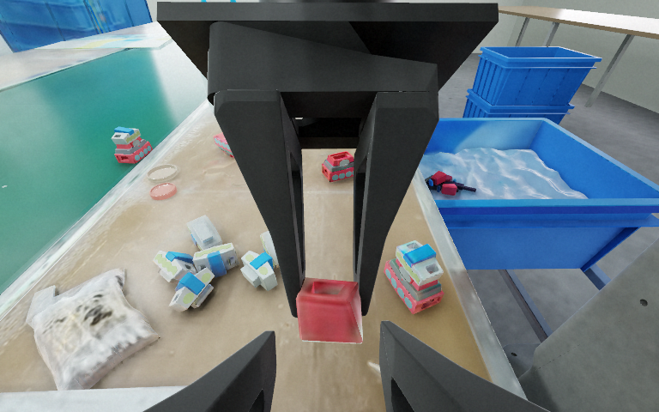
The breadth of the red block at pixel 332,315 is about 22 mm.
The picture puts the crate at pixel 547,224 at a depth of 543 mm.
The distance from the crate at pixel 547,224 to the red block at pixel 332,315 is 633 mm.
